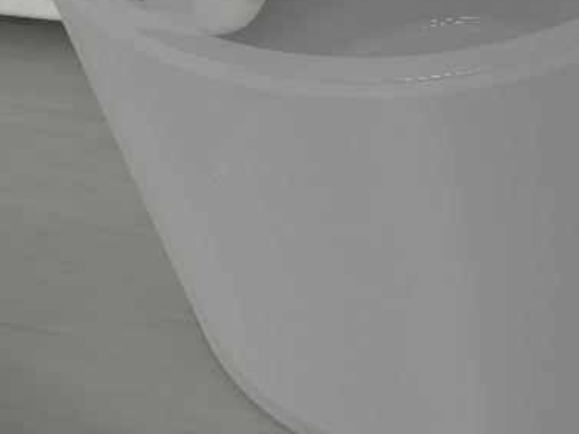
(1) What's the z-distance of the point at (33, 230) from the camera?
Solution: 46.0 centimetres
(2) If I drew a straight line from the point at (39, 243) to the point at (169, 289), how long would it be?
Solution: 2.4 centimetres
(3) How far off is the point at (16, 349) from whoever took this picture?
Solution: 44.6 centimetres
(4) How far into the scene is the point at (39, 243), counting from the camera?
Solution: 45.8 centimetres
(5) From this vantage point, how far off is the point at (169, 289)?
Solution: 45.0 centimetres
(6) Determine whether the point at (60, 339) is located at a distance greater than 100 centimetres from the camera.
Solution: Nope
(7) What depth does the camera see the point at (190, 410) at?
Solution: 43.6 centimetres
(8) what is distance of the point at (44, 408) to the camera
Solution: 43.9 centimetres
